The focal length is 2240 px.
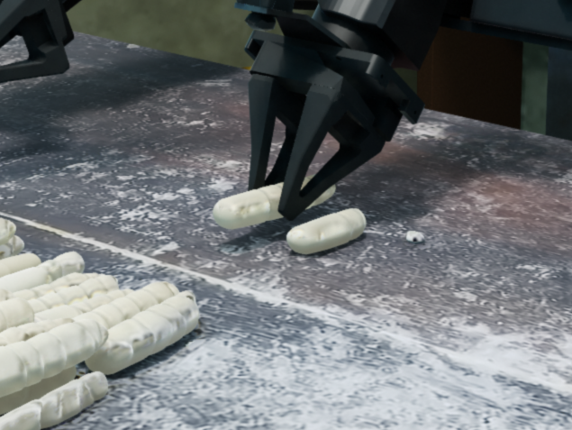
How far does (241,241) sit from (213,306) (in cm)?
11.2

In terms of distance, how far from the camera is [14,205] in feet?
4.647

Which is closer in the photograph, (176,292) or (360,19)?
(176,292)

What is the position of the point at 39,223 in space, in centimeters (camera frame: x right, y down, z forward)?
(-15.3, 0.5, 138.4)

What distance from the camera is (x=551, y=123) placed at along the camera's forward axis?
1.808 meters

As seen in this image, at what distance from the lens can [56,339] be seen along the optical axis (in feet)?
3.622

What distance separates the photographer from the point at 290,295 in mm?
1262

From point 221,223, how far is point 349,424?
26.1 centimetres

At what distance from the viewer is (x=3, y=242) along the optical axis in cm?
129.4

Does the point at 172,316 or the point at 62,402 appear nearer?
the point at 62,402

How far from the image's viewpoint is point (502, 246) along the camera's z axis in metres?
1.340

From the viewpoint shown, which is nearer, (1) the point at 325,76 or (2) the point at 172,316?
(2) the point at 172,316

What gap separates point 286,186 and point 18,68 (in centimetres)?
23.7

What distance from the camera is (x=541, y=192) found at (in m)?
1.440

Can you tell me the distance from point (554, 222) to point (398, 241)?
10.4 cm

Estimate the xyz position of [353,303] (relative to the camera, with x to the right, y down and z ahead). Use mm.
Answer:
(38, 49, 1250)

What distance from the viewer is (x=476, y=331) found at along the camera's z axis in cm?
120.9
